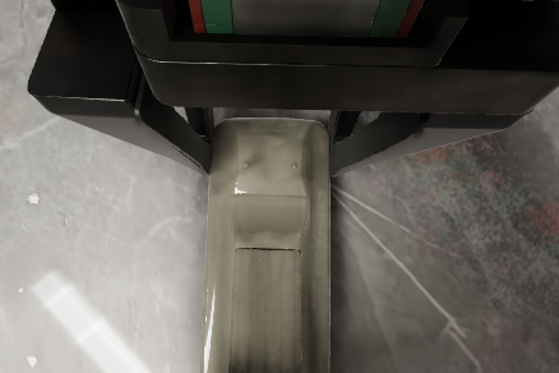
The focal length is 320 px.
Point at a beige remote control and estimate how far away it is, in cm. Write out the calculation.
Location: (260, 178)
Edge pixels: (204, 291), (330, 292)
Size in pixels = √((330 - 204)² + (292 - 291)²) = 126 px
True size ≈ 4.8 cm
Depth = focal length × true size / size in pixels = 320 × 4.8 / 126 = 12.2 cm
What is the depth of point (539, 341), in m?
0.14
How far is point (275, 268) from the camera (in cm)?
11.5
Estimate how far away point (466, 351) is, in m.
0.14
